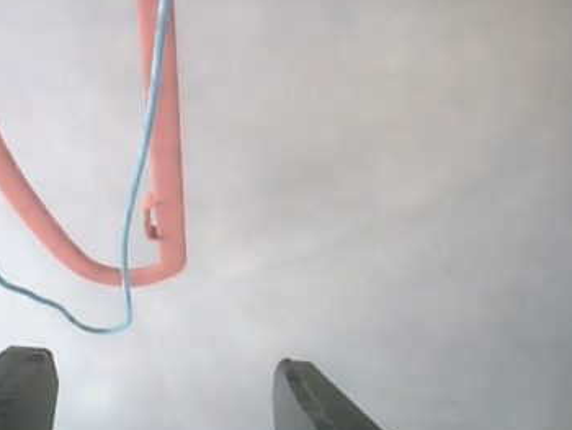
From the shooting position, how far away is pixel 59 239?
1.537 ft

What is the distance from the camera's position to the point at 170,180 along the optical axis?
0.436m

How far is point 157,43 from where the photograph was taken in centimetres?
28.0

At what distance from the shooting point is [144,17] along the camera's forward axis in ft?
1.149

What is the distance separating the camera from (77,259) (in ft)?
1.590

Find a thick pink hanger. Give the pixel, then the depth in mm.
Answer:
(23, 201), 440 mm
